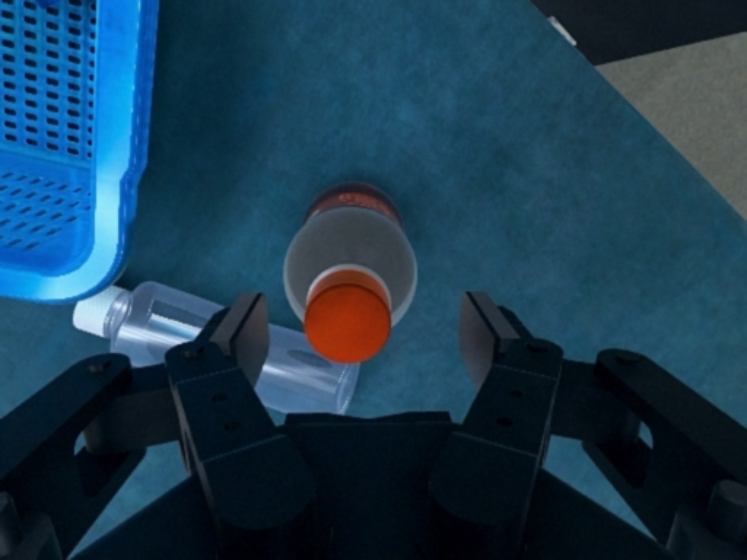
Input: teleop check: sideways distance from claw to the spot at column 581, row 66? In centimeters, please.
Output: 13.2 cm to the right, approximately.
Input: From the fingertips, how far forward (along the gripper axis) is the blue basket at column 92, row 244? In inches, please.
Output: Around 2.2 in forward.
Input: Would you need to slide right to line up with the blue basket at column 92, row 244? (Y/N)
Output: N
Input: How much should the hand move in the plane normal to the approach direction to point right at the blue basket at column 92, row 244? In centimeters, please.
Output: The gripper should go 11.6 cm to the left and 1.2 cm up.
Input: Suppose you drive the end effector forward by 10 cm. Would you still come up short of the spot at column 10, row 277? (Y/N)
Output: N
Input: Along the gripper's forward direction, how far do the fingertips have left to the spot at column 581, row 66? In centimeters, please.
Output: Looks like 16.0 cm.
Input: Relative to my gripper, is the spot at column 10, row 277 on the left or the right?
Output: The answer is left.
